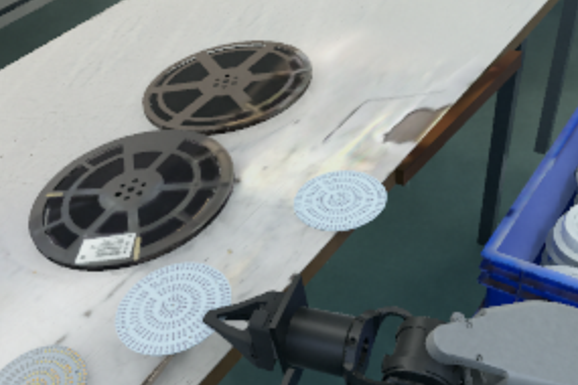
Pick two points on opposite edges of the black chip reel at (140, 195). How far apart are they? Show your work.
Real size ≈ 32.4 cm
Opposite edges: (36, 248), (228, 152)
Apparent size = sqrt((228 - 36)^2 + (248 - 152)^2) = 215 px
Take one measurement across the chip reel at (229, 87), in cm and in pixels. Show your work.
Real size ≈ 32.1 cm
Opposite edges: (144, 109), (311, 67)
Apparent size = sqrt((311 - 144)^2 + (109 - 67)^2) = 172 px
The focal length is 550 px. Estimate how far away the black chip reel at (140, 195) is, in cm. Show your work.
Depth = focal length * real size / apparent size = 550 * 32.4 / 215 = 82.9 cm
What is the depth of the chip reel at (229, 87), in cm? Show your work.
Depth = focal length * real size / apparent size = 550 * 32.1 / 172 = 102.6 cm
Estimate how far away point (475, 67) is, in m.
0.935
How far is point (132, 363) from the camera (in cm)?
63.5
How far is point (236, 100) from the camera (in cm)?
98.5
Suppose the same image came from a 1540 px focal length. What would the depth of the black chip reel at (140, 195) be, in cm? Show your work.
Depth = focal length * real size / apparent size = 1540 * 32.4 / 215 = 232.1 cm
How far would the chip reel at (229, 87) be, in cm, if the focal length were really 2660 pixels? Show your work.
Depth = focal length * real size / apparent size = 2660 * 32.1 / 172 = 496.4 cm
